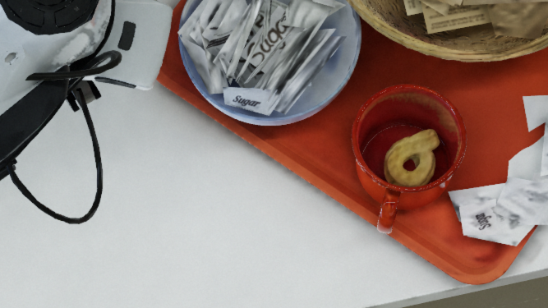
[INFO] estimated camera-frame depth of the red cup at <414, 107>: 1.8 m.
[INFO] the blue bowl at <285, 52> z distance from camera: 1.8 m.
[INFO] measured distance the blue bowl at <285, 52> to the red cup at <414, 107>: 0.1 m.
